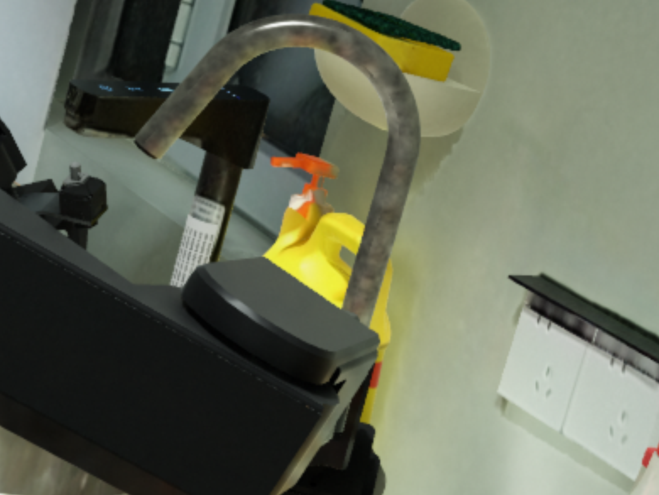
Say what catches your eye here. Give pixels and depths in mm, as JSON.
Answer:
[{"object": "grey tap", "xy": [360, 281], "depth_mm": 1594}]

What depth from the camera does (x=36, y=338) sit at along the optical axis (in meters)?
0.921

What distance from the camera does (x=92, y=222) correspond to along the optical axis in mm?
1456

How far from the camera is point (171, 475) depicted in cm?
95.0

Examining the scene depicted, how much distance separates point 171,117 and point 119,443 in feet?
2.094

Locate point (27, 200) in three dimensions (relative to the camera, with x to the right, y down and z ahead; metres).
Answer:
(-0.214, -0.034, 1.500)

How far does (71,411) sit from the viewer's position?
36.73 inches

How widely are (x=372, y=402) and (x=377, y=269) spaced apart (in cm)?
14.4

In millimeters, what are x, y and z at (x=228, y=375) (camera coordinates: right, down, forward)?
(-45, 57, 942)

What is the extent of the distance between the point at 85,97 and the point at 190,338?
0.744 m

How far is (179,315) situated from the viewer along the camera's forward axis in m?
0.955

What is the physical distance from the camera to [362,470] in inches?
53.41

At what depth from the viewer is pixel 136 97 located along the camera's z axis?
167.8cm

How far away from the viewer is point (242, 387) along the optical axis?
3.101 feet
